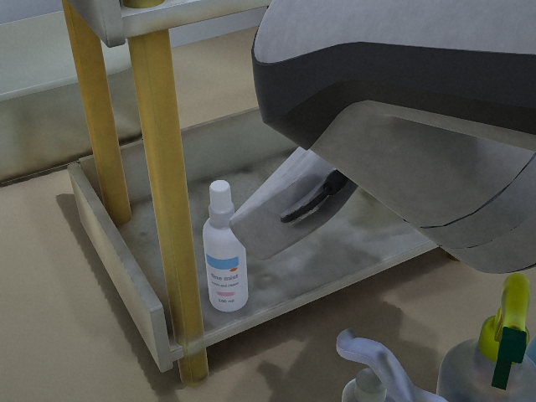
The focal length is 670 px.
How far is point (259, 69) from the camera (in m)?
0.28
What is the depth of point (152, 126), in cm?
45.8
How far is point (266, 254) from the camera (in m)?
0.42
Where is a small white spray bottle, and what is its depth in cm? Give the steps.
Location: (225, 275)
Endpoints: (206, 266), (246, 261)
Size in the image = sqrt((246 - 206)^2 + (266 - 261)^2) = 40 px
Actual size: about 3.6 cm
Distance = focal length * actual size / size in the image = 670 * 3.6 / 40 = 60.3 cm
